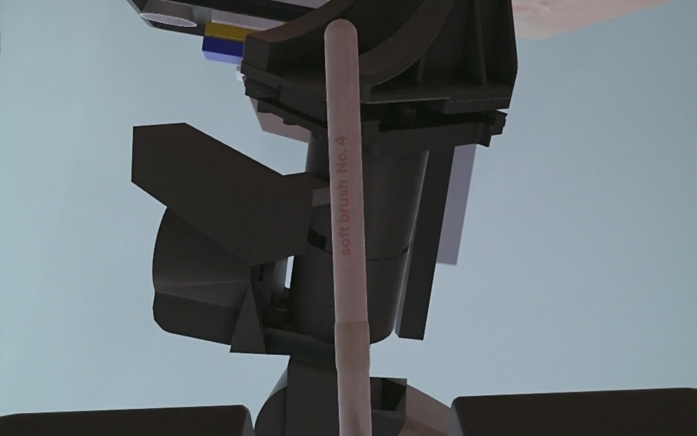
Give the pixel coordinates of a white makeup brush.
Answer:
[359,390]

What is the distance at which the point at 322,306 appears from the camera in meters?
0.343

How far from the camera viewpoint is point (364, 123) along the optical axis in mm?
278

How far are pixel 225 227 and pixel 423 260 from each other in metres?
0.749

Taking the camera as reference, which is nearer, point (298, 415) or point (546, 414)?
point (546, 414)

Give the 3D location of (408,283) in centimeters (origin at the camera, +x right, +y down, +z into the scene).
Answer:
(8.4, 9.0, 99.5)

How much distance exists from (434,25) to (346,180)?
0.157 metres

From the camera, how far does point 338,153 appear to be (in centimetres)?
15.7

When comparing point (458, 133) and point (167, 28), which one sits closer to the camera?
point (458, 133)

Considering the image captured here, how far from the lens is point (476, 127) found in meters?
0.330

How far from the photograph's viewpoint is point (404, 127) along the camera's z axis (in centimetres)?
31.0

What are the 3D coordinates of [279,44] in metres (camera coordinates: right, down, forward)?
(-0.030, -0.074, 0.307)

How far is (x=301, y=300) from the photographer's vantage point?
35.0 cm

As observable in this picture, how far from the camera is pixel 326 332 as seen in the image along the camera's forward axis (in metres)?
0.346

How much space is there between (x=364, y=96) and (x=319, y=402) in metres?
0.147

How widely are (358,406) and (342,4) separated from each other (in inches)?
8.74

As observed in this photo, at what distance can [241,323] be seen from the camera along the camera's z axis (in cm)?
34.6

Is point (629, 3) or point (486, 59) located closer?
point (486, 59)
